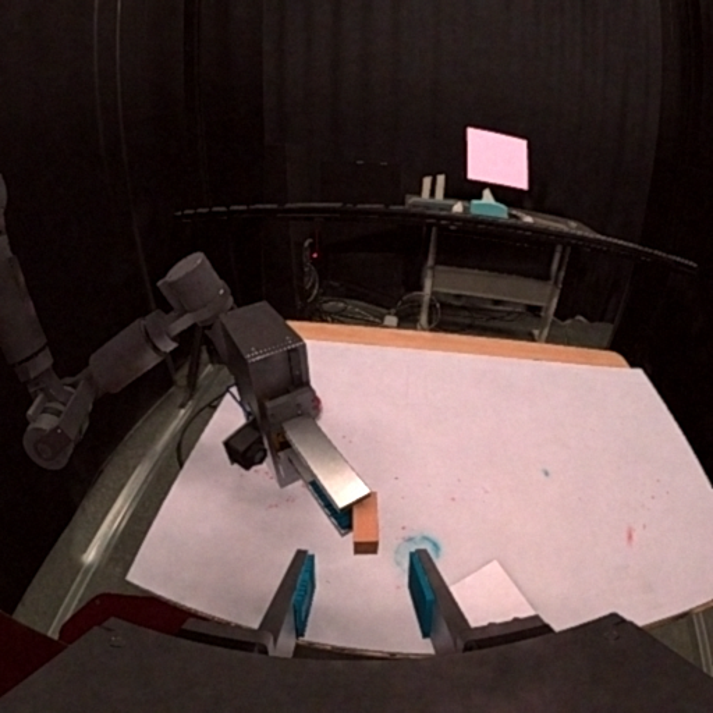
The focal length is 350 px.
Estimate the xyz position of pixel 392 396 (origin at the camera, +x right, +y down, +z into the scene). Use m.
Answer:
(0.054, 0.061, 0.534)

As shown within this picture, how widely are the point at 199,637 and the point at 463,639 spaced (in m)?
0.072

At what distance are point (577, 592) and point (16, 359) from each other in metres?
0.665

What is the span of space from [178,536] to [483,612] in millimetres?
333

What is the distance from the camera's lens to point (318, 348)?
0.639 m

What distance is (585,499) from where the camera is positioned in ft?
1.182

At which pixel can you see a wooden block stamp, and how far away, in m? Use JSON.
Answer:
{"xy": [369, 511], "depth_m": 0.196}

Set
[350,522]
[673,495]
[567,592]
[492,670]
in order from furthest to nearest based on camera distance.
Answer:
[673,495], [567,592], [350,522], [492,670]

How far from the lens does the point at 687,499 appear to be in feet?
1.056

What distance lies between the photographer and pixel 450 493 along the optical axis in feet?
1.272

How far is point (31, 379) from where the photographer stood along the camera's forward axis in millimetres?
288

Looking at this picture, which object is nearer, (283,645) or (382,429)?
(283,645)

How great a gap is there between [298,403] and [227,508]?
21.7cm

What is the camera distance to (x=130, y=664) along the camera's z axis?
4.5 centimetres

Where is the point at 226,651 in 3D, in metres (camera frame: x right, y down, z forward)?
(-0.032, 0.072, 0.060)

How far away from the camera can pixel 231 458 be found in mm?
249

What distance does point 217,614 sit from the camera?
0.259 m

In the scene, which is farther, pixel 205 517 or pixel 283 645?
pixel 205 517
